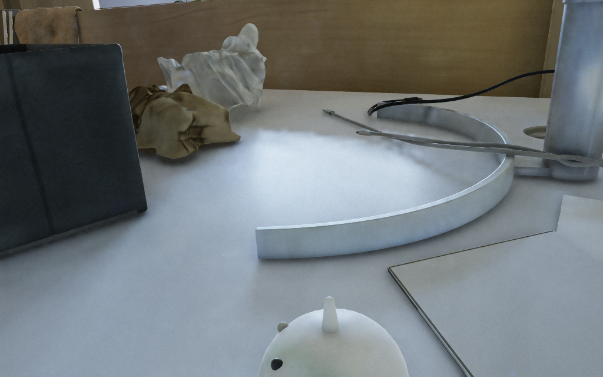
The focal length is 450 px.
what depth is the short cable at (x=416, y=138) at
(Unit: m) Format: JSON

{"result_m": 0.471}

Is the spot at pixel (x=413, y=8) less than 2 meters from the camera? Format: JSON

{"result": true}

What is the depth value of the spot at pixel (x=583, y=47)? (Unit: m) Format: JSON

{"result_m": 0.342}

